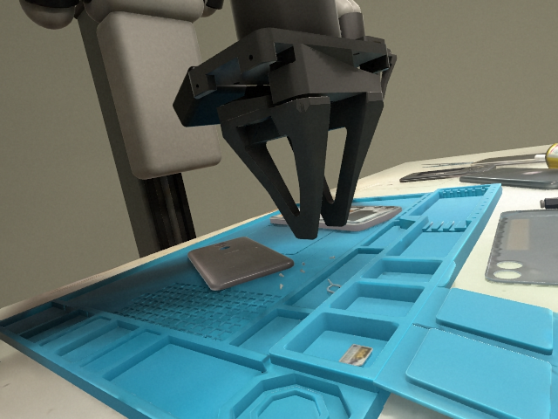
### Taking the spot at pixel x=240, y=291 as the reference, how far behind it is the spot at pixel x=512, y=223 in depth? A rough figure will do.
4 centimeters

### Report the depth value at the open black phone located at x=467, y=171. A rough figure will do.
58 centimeters

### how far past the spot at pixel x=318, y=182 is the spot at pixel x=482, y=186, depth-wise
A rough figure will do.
24 centimeters

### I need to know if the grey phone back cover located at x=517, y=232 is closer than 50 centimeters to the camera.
yes

